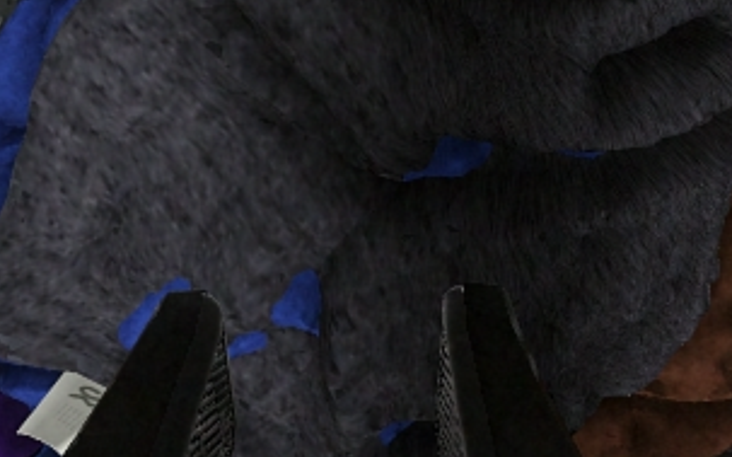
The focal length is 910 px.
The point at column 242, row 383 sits 271 mm from the camera.
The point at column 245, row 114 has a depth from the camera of 234 mm.
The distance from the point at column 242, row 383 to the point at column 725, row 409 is 141 mm.
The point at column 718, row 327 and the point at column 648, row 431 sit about 42 mm from each other.
